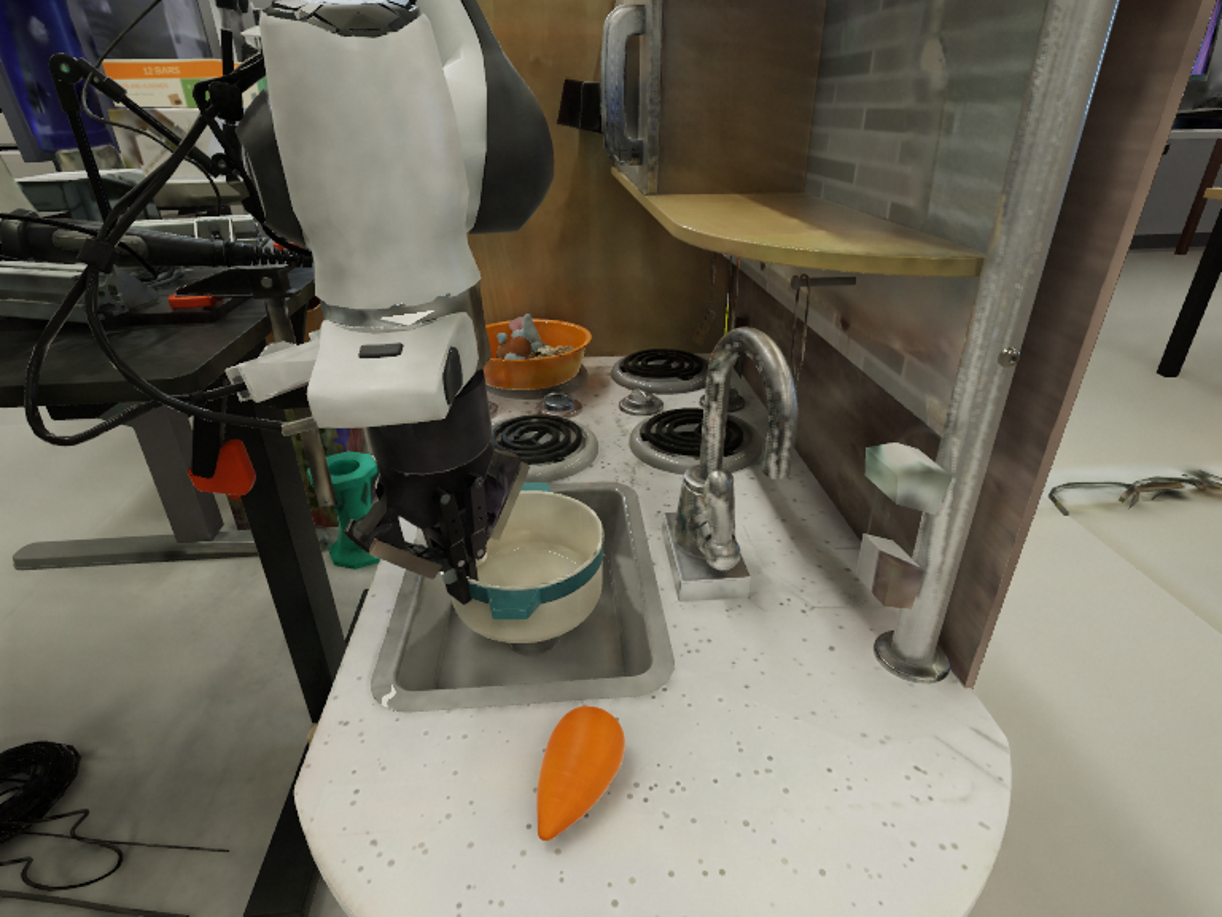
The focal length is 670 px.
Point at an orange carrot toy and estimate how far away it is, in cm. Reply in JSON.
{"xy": [592, 733], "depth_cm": 33.6}
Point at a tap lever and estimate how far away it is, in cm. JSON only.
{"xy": [715, 503], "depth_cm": 42.4}
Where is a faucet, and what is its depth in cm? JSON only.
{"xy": [785, 417], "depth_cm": 36.9}
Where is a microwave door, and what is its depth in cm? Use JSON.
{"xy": [643, 23], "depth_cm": 50.9}
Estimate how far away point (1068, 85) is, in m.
0.265
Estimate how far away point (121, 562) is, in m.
1.459
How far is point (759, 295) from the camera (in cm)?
77.3
